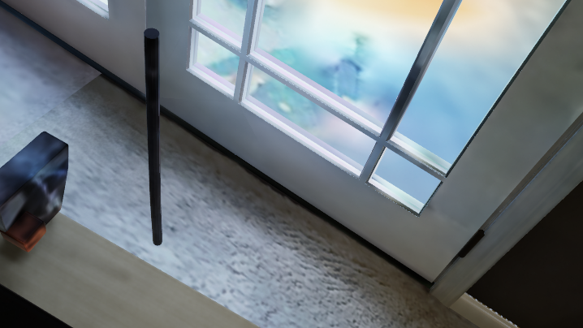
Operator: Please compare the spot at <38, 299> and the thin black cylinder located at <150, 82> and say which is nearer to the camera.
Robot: the thin black cylinder located at <150, 82>
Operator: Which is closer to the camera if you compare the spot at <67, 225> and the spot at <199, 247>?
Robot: the spot at <67, 225>
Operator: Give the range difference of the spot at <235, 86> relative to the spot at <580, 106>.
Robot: approx. 454mm
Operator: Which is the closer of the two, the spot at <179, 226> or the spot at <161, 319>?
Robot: the spot at <161, 319>
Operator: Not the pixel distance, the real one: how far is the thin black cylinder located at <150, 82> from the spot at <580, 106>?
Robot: approx. 786mm
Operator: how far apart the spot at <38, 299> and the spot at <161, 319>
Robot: approx. 115mm
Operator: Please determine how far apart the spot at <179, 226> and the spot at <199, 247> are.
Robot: approx. 73mm
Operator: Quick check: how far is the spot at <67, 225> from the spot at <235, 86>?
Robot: approx. 803mm
